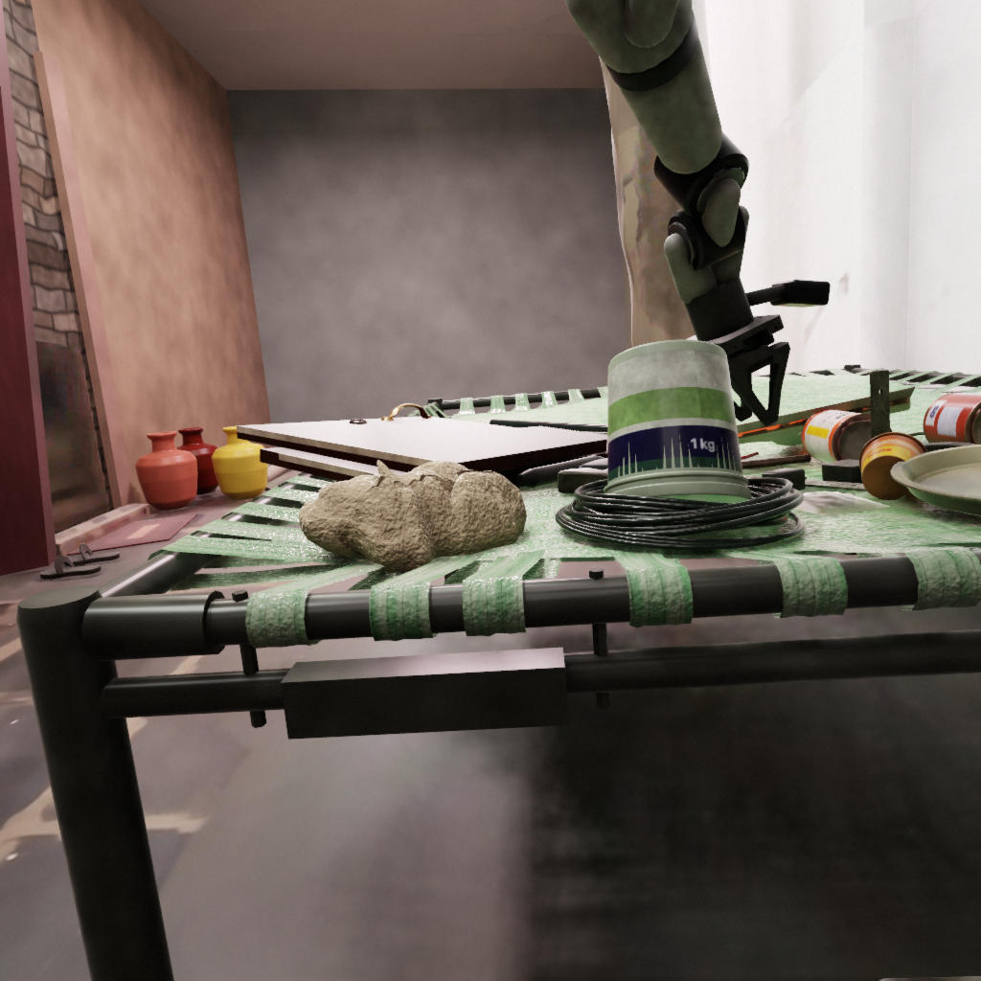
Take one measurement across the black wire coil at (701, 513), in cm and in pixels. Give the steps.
Physical size ≈ 17.7 cm
Edges: (554, 515), (793, 512)
Size in pixels = √((793 − 554)² + (515 − 512)²) = 239 px
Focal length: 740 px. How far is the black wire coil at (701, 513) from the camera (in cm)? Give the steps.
Depth = focal length × physical size ÷ size in pixels = 740 × 17.7 ÷ 239 = 54.8 cm
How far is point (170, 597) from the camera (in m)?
0.389
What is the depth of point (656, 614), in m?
0.366
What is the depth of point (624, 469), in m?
0.563
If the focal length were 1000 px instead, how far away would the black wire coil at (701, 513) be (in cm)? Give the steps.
Depth = focal length × physical size ÷ size in pixels = 1000 × 17.7 ÷ 239 = 74.1 cm
